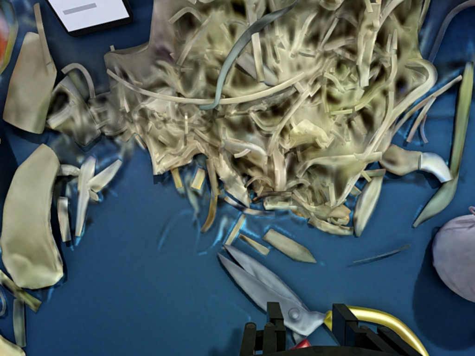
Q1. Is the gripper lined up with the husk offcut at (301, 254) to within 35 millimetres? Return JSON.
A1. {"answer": true}

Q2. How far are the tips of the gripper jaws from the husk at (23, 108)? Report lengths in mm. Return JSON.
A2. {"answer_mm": 325}

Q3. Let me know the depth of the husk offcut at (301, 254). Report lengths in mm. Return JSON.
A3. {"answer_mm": 271}

